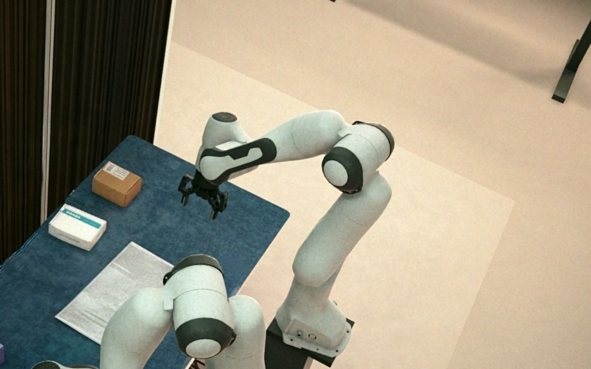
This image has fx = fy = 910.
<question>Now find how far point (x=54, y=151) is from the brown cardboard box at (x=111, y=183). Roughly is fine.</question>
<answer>25cm</answer>
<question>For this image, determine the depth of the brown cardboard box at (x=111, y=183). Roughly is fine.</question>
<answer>279cm</answer>
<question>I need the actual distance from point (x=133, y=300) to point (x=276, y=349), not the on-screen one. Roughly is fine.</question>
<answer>94cm</answer>
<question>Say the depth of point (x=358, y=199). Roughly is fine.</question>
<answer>218cm</answer>
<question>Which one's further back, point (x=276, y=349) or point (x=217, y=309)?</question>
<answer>point (x=276, y=349)</answer>
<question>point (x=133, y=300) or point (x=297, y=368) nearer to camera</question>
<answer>point (x=133, y=300)</answer>
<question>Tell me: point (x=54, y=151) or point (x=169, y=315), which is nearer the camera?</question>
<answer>point (x=169, y=315)</answer>
